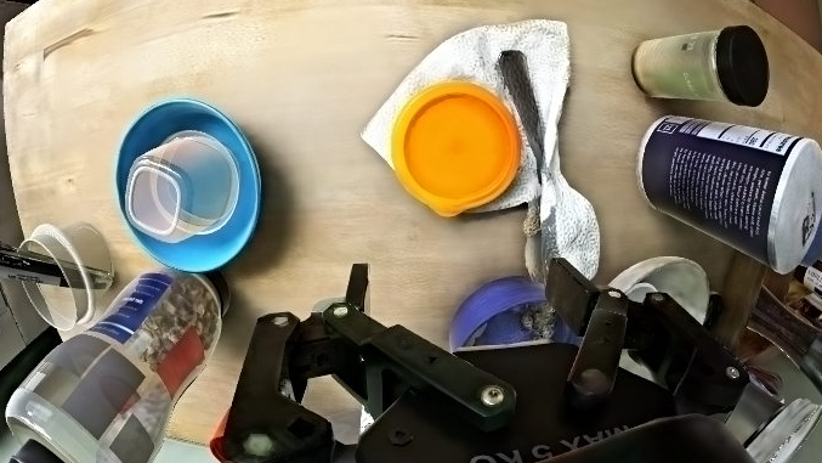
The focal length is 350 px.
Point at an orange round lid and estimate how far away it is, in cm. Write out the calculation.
Location: (442, 152)
Endpoints: (409, 100), (501, 193)
Span in the image = sqrt((501 - 409)^2 + (193 - 100)^2) = 131 px
Real span: about 7.9 cm
Distance = focal length * real span / span in the image = 350 * 7.9 / 131 = 21.1 cm
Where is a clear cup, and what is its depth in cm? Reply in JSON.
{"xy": [170, 203], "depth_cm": 17.0}
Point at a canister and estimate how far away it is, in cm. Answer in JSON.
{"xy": [704, 169], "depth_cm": 16.8}
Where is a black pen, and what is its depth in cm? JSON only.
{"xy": [34, 264], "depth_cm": 18.4}
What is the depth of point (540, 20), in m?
0.201
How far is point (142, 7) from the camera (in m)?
0.185
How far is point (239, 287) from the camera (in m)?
0.264
